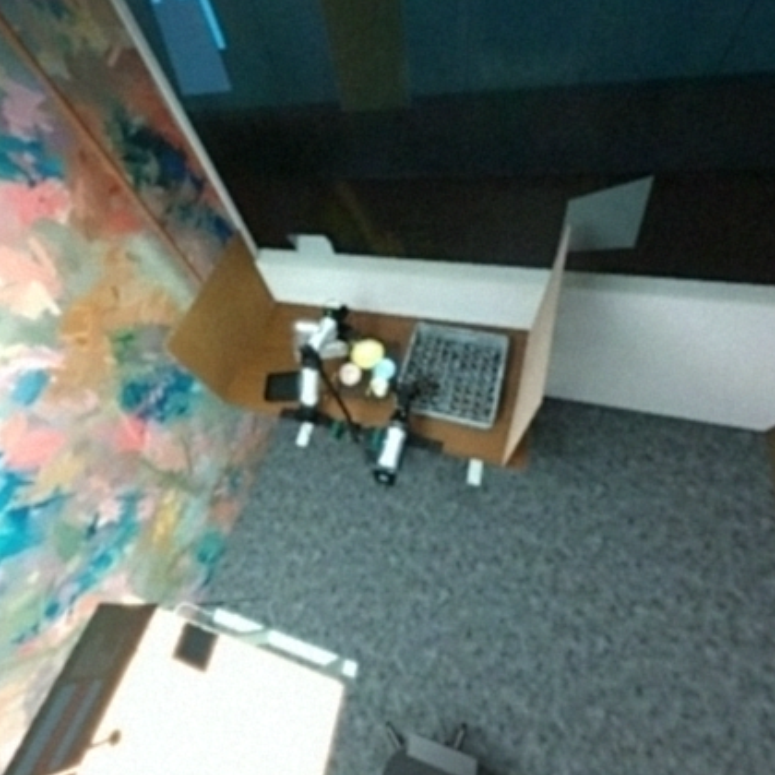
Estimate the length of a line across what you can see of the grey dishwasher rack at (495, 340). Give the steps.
Physical size ≈ 50.3 cm
Edges: (404, 366), (499, 383)
Size in the image = √((499 - 404)² + (383 - 366)²) = 97 px
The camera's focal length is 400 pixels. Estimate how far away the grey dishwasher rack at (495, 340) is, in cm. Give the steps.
Distance = focal length × physical size / size in the image = 400 × 50.3 / 97 = 207.4 cm
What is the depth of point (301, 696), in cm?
155.9
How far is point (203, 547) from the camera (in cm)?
246.3
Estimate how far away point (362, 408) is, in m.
2.158
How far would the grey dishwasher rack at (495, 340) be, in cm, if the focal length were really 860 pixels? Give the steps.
Distance = focal length × physical size / size in the image = 860 × 50.3 / 97 = 446.0 cm
